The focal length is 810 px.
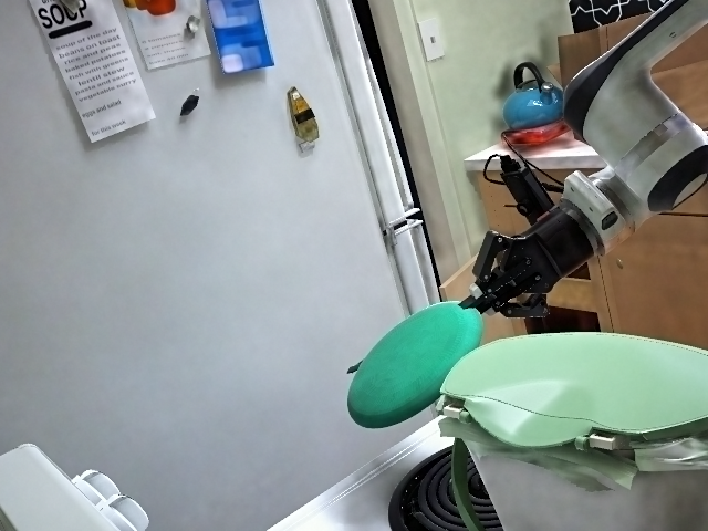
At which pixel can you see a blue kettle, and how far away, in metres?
[549,106], 2.441 metres

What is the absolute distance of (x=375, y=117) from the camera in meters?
1.300

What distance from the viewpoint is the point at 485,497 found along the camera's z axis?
972mm

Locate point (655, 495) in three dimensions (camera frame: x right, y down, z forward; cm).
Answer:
(21.8, 16.6, 58.6)

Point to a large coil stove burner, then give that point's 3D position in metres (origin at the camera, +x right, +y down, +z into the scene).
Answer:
(439, 524), at (0.094, 0.285, 0.893)

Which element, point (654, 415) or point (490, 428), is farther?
point (490, 428)

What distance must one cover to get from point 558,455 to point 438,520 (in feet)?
1.099

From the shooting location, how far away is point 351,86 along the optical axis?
4.159 ft

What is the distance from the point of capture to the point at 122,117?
1.053 meters

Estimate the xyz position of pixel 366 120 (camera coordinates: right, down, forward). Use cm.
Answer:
(2.0, -23.1, 129.0)

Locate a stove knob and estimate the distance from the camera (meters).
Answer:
(127, 513), 0.737 meters

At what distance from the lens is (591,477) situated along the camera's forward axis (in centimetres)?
60.7

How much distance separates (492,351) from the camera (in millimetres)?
764

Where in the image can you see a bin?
(584, 391)

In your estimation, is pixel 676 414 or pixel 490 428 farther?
pixel 490 428

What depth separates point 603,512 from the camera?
619mm

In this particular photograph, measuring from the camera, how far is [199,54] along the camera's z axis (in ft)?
3.655

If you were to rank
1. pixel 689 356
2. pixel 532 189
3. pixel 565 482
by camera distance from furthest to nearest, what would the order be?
pixel 532 189, pixel 689 356, pixel 565 482

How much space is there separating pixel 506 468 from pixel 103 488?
0.396m

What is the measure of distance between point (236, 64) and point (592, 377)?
698 millimetres

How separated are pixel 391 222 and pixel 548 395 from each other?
2.314 ft

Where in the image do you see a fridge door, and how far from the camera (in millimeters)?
[408, 243], 1362 millimeters

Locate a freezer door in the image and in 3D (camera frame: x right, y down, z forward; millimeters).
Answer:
[364,90], at (17, -277, 1283)
